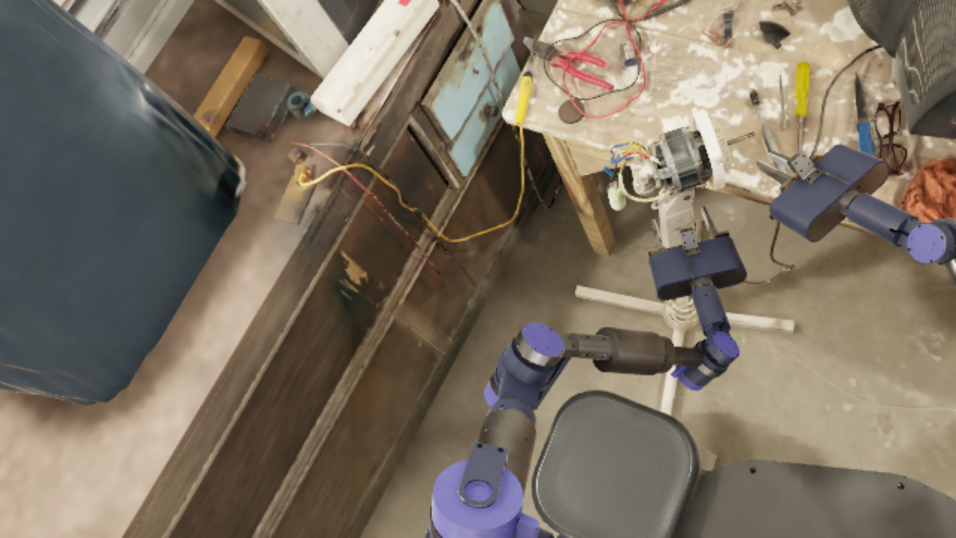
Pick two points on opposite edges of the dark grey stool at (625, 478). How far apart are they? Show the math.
Real size ≈ 33.1 cm
Opposite edges: (543, 446), (691, 504)
Apparent size = √((691 − 543)² + (504 − 446)²) = 159 px
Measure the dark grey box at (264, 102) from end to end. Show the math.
Real size ≈ 13.5 cm
Opposite edges: (246, 137), (278, 79)
Apparent size = √((278 − 246)² + (137 − 79)²) = 66 px
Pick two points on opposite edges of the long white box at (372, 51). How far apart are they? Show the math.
Real size ≈ 9.4 cm
Opposite edges: (355, 38), (393, 67)
Apparent size = √((393 − 355)² + (67 − 38)²) = 48 px
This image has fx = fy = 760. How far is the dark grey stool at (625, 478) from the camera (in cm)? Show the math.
Depth = focal length × real size / apparent size = 760 × 33.1 / 159 = 158.2 cm
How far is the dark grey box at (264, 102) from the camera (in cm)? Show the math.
Depth = focal length × real size / apparent size = 760 × 13.5 / 66 = 155.5 cm
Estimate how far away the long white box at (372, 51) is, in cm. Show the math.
Depth = focal length × real size / apparent size = 760 × 9.4 / 48 = 148.8 cm
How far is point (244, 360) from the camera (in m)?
1.427
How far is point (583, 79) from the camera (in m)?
1.578
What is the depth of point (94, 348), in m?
1.328
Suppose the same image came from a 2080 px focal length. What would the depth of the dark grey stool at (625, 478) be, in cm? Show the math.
Depth = focal length × real size / apparent size = 2080 × 33.1 / 159 = 433.0 cm
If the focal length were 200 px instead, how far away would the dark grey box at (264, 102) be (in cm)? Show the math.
Depth = focal length × real size / apparent size = 200 × 13.5 / 66 = 40.9 cm
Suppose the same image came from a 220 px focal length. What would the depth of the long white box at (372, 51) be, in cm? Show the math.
Depth = focal length × real size / apparent size = 220 × 9.4 / 48 = 43.1 cm
